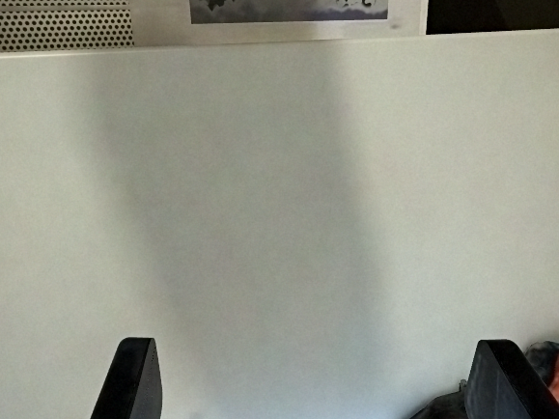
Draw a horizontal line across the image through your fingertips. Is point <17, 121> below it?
No.
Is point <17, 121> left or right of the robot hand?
Left.
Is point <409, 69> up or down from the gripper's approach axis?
Up.
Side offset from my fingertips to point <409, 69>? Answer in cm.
Right by 8.4 cm.
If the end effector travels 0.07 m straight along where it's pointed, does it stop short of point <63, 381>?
Yes.
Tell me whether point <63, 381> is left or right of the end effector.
Left.
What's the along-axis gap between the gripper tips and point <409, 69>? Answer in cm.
21.3 cm.
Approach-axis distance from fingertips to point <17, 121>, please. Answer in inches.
5.3 in.
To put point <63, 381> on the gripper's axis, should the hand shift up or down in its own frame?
Down.
